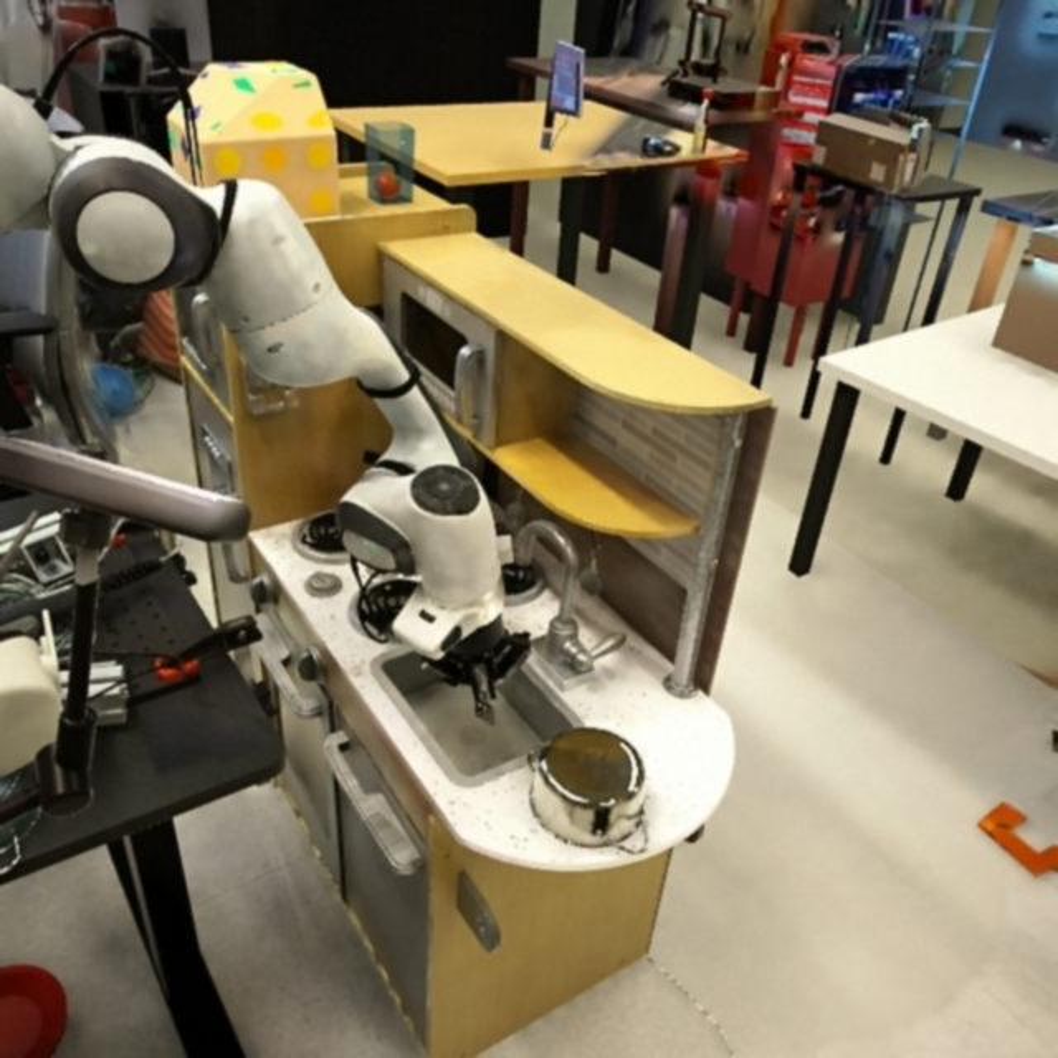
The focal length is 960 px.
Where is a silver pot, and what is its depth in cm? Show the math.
Location: (586, 781)
Edges: (585, 727), (590, 847)
Size in the image = √((590 − 585)² + (847 − 727)²) = 120 px
Real size ≈ 12.9 cm
Distance from the camera = focal length × real size / size in the image = 960 × 12.9 / 120 = 103.2 cm
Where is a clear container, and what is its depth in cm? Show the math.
Location: (384, 152)
Edges: (389, 121), (389, 204)
Size in the image = 204 − 121 = 83 px
Real size ≈ 12.4 cm
Distance from the camera = focal length × real size / size in the image = 960 × 12.4 / 83 = 143.4 cm
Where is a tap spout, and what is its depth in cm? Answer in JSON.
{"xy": [572, 566], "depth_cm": 116.6}
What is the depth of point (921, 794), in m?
1.870
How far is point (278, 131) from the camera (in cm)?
124.6
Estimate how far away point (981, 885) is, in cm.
170.0
